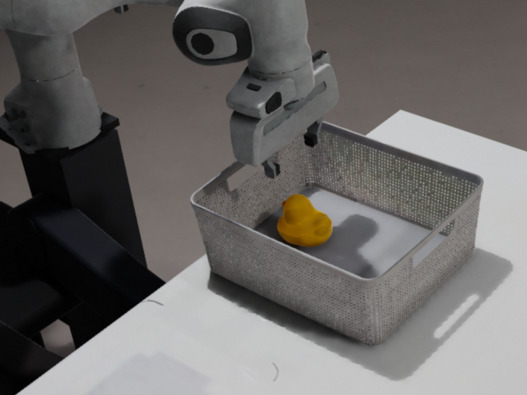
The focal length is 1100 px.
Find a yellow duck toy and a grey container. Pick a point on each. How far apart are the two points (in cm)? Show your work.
Yellow duck toy: at (316, 226), depth ≈ 163.5 cm
Grey container: at (387, 256), depth ≈ 162.5 cm
Difference in the image plane ≈ 11.3 cm
Depth difference = 163.5 - 162.5 = 1.0 cm
Distance = sqrt(difference in the image plane^2 + depth difference^2) = sqrt(11.3^2 + 1.0^2) = 11.3 cm
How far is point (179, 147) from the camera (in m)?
3.382
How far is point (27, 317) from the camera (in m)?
2.089
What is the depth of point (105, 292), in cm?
199.2
